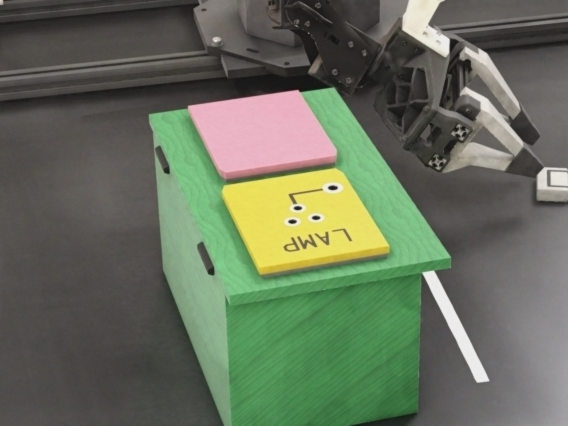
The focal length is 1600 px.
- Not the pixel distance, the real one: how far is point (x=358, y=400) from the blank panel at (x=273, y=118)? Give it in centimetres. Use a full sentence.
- The vector from point (x=358, y=400) to the blank panel at (x=273, y=118) has a length of 21.1 cm.
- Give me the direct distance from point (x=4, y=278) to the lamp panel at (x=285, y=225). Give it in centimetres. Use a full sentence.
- distance from point (x=4, y=278) to the lamp panel at (x=285, y=225) is roughly 28.8 cm
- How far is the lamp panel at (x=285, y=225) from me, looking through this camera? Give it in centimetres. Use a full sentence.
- Relative to the camera, the lamp panel at (x=285, y=225) sits at a depth of 97.5 cm.
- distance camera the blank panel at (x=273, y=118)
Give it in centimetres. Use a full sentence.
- The blank panel at (x=273, y=118) lies at roughly 109.6 cm from the camera.
